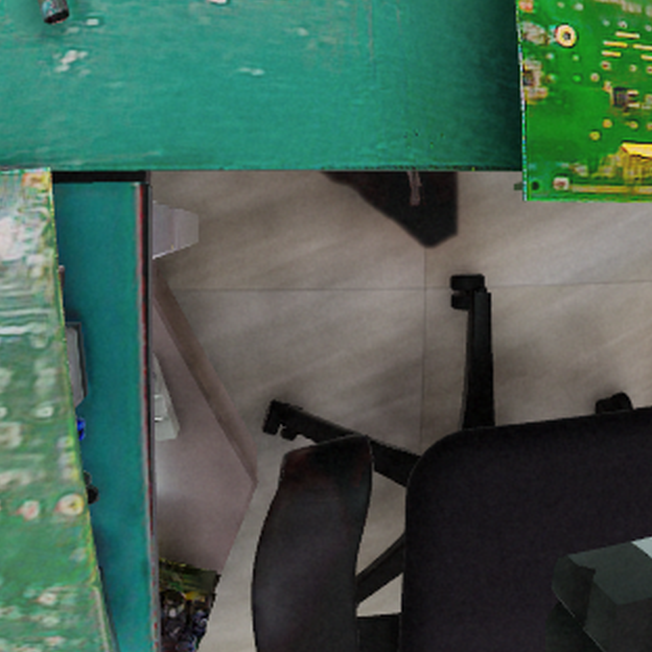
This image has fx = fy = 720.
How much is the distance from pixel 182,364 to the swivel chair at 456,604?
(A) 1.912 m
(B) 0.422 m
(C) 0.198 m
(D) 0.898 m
B

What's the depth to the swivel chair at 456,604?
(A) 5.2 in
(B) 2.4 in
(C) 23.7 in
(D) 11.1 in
C

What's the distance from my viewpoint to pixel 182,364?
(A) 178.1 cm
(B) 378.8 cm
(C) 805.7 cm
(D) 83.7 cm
D

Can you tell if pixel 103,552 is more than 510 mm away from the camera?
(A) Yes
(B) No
B

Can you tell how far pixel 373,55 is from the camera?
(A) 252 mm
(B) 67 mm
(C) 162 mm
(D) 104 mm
A

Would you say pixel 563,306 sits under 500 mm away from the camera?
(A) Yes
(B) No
B

